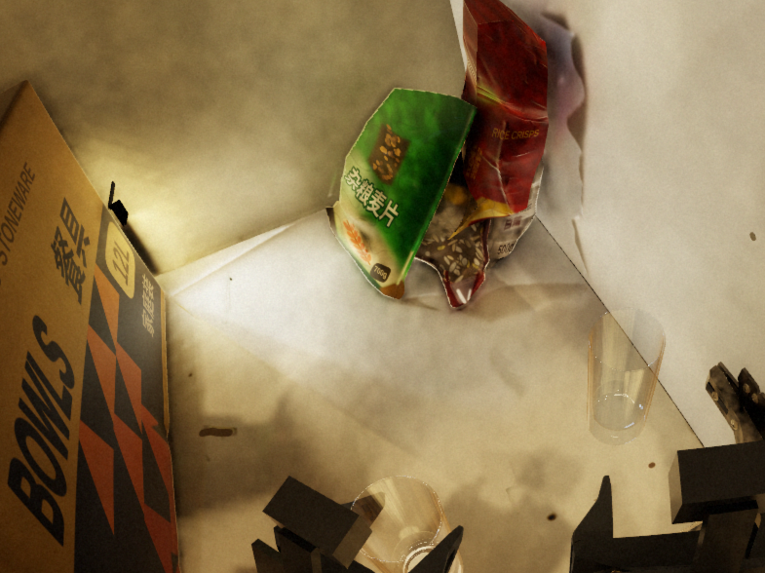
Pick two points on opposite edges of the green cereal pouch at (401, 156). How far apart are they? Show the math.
Actual size: about 21.9 cm
Endpoints: (358, 266), (428, 91)
Size in pixels = sqrt((428 - 358)^2 + (266 - 91)^2) = 188 px
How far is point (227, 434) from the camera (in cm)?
59.2
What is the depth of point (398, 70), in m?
0.726
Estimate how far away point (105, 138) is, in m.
0.683
